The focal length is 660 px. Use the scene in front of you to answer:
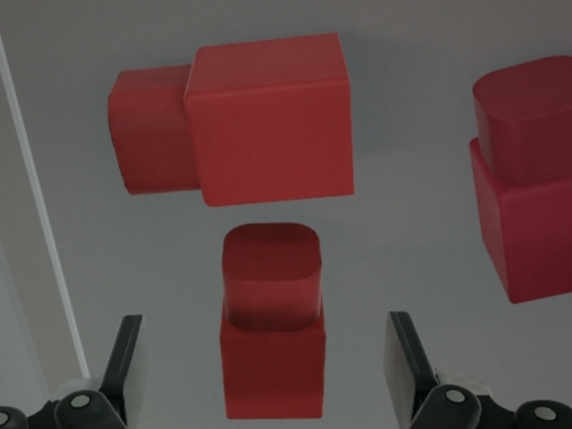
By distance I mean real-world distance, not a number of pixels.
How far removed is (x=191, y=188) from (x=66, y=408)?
0.060 metres

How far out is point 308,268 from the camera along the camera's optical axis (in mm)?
186

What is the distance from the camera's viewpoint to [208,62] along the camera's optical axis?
163 millimetres

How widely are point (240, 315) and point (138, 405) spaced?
3.8cm

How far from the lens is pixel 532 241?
17.3 centimetres

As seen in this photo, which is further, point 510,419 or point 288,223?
point 288,223

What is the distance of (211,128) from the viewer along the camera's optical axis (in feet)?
0.500

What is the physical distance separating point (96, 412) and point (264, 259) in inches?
2.57

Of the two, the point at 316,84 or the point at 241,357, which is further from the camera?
the point at 241,357

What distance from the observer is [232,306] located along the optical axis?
189 mm

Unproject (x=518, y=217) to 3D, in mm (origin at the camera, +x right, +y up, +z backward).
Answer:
(59, -1, -169)

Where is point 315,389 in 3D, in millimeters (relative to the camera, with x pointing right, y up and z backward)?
(9, -55, -205)

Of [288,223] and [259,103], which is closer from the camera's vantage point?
[259,103]

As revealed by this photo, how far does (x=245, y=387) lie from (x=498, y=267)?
0.277ft

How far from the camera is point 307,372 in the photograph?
0.200 m

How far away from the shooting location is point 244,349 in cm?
19.4

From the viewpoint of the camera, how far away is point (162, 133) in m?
0.155

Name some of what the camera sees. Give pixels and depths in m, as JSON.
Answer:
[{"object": "red block", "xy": [278, 293], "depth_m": 0.184}]
